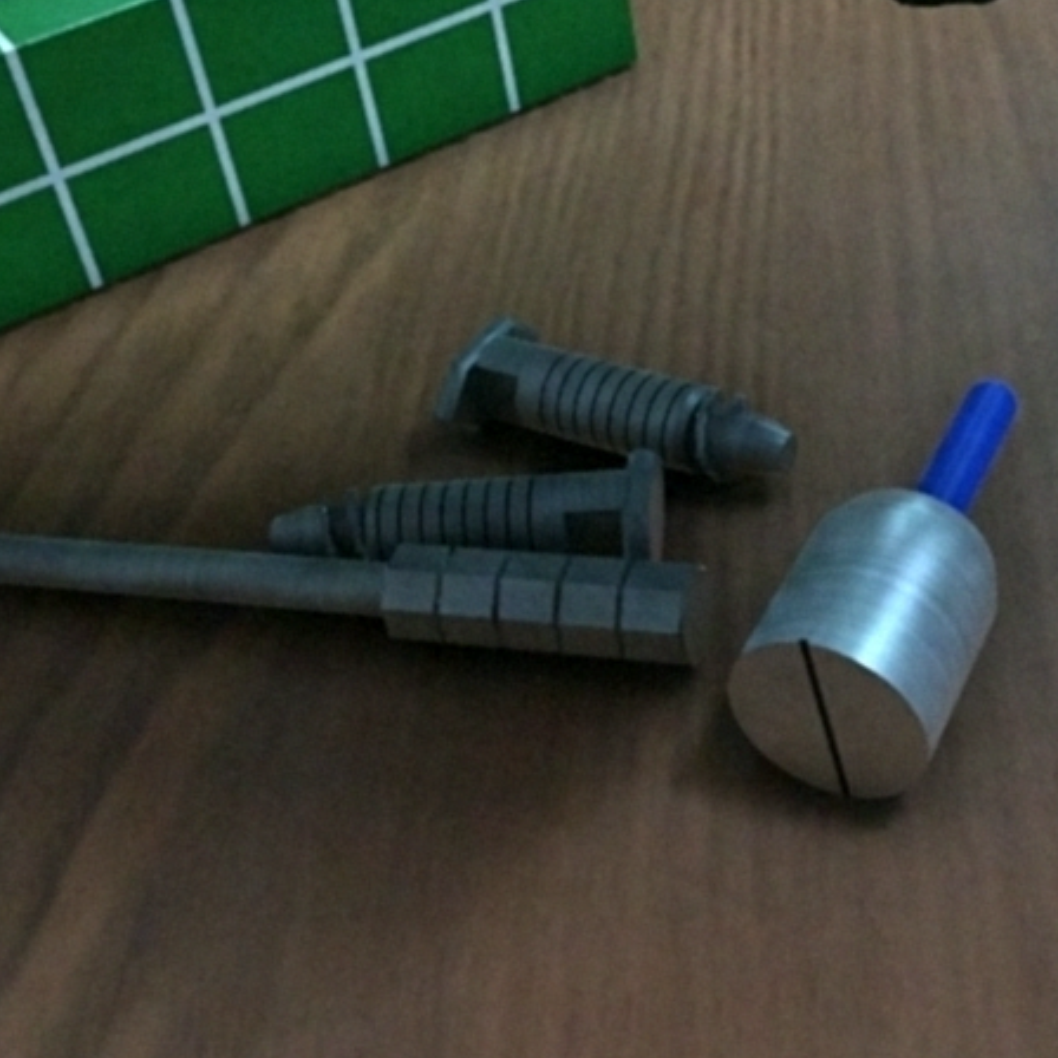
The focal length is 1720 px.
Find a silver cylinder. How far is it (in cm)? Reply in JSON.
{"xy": [844, 693], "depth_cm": 15.9}
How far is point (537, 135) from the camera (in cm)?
29.4
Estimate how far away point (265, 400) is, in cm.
24.2
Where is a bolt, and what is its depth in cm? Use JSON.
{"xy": [676, 409], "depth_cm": 20.6}
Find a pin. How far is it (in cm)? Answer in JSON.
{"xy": [627, 605], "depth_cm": 18.0}
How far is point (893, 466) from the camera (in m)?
0.21
